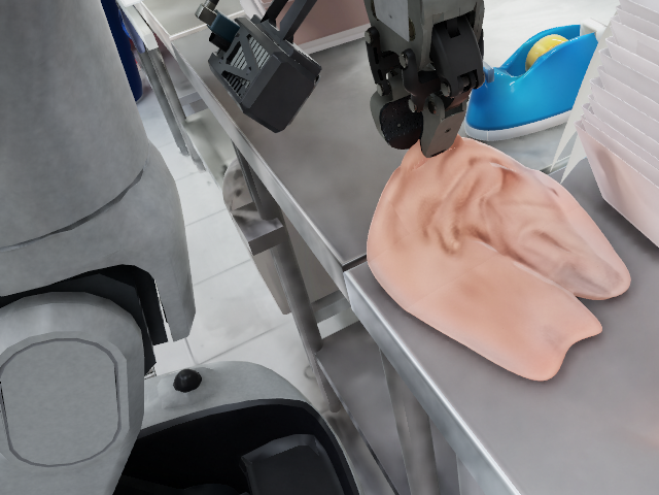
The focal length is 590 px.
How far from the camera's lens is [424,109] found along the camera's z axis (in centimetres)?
34.7

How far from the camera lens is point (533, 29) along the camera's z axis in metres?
0.62

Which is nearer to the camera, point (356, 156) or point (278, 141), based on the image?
point (356, 156)

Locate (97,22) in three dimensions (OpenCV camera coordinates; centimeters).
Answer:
(-16.3, -15.8, 41.3)

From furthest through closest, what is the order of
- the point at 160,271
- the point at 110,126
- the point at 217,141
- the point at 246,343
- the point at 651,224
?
the point at 217,141, the point at 246,343, the point at 160,271, the point at 110,126, the point at 651,224

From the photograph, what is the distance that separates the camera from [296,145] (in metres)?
0.54

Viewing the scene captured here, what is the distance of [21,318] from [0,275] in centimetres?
5.0

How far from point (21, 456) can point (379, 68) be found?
45.1 cm

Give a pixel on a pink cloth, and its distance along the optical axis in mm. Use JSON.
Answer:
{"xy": [518, 239], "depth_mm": 383}

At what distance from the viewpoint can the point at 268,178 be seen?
54.0cm

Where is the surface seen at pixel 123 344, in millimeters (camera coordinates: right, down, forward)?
(-173, 81, 493)

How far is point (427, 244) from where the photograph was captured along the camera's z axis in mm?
384

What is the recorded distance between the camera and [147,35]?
1049mm

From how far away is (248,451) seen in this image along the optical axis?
1033 mm

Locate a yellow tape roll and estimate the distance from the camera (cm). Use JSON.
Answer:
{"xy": [542, 48], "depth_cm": 46.2}

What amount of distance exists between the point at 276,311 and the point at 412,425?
1022mm

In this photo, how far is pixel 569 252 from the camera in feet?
1.21

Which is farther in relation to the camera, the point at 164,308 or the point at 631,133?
the point at 164,308

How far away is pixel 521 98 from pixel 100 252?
0.35m
